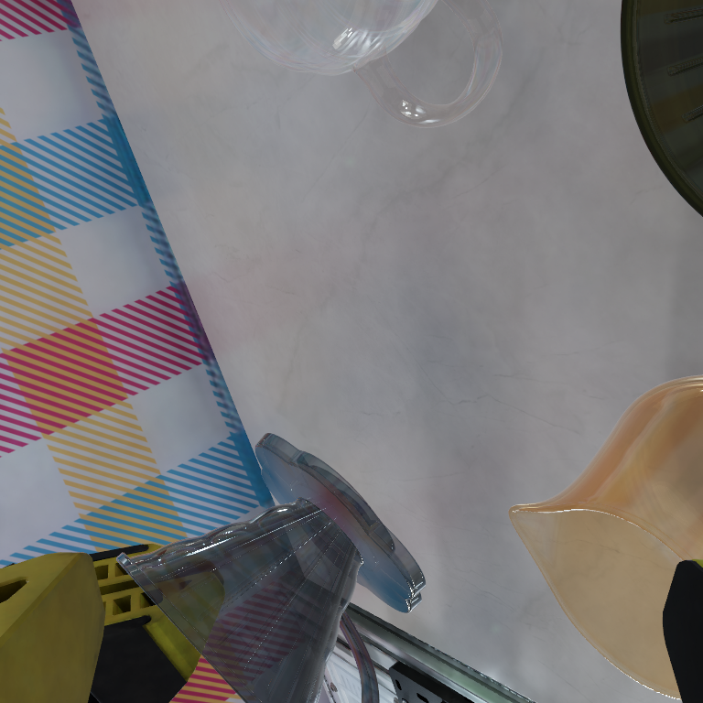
The camera's distance to pixel [192, 406] comes out to 77.8 cm.
The Euclidean distance from the clear glass vessel @ [348, 32] to the grey dripper @ [319, 537] measures 18.5 cm.
The clear glass vessel @ [348, 32] sits 23.6 cm from the camera.
Between pixel [280, 162] and the grey dripper @ [319, 537], the one more in the foreground is the grey dripper @ [319, 537].
Comparing pixel [105, 251] and pixel [684, 621], the more distant object is pixel [105, 251].
The range from the camera to pixel [640, 248] is 29.1 cm.
When pixel [546, 237] and pixel [1, 479] are compared by distance to the camera, the closer is pixel [546, 237].
